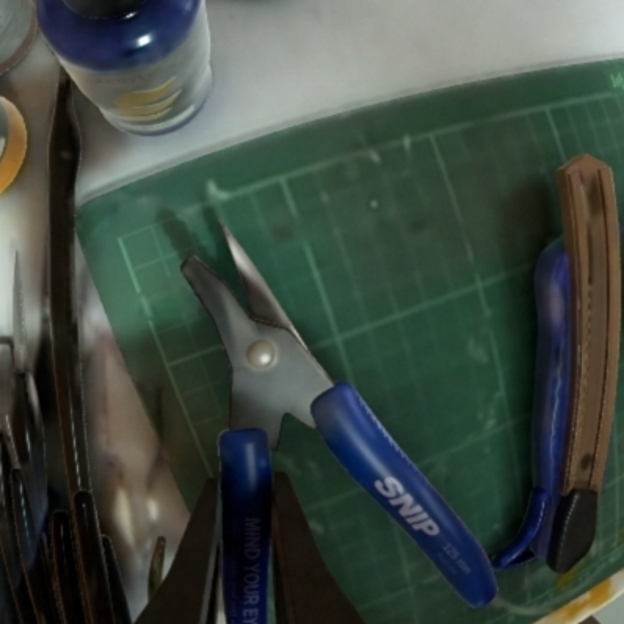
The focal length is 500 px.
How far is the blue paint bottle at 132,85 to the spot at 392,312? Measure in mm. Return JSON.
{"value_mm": 97}
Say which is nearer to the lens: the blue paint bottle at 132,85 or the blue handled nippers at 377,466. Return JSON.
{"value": "blue paint bottle"}
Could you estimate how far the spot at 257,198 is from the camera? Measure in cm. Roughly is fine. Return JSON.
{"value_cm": 14}
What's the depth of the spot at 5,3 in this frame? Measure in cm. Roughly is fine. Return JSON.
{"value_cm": 10}
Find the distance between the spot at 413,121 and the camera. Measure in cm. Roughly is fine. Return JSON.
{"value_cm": 15}
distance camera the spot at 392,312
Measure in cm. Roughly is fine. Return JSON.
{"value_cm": 15}
